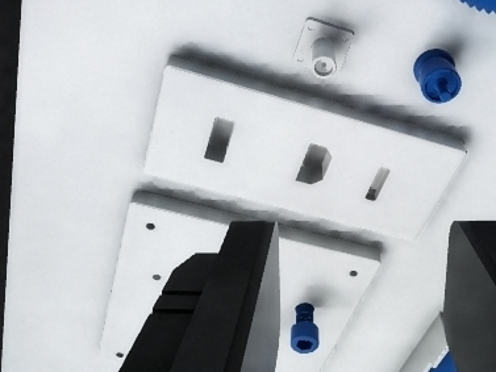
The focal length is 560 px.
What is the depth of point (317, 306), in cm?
26.3
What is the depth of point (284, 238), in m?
0.239
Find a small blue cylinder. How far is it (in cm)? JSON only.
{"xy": [307, 343], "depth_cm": 25.2}
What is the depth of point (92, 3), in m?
0.189
